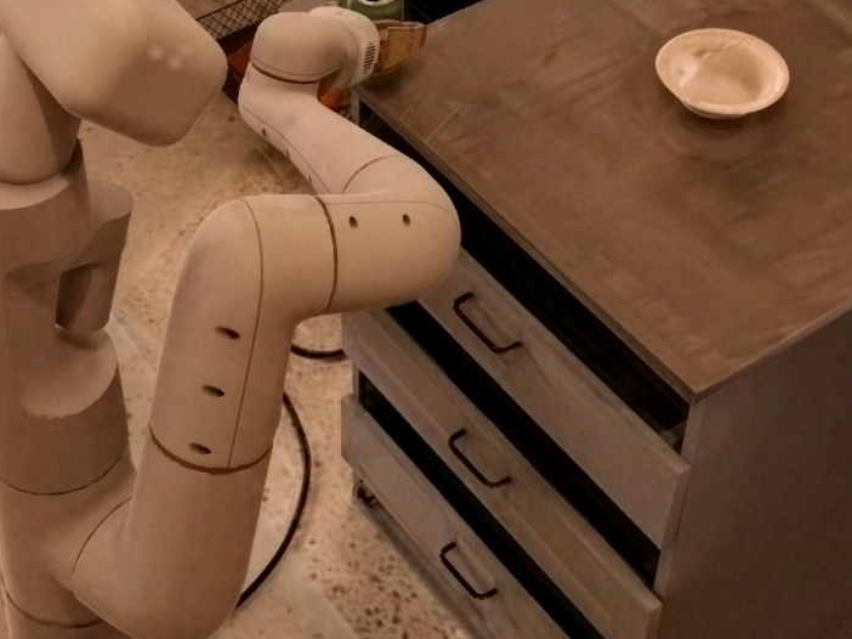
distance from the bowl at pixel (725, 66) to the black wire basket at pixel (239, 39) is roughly 5.2 feet
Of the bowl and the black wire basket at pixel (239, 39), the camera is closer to the bowl.
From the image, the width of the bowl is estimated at 0.5 feet.
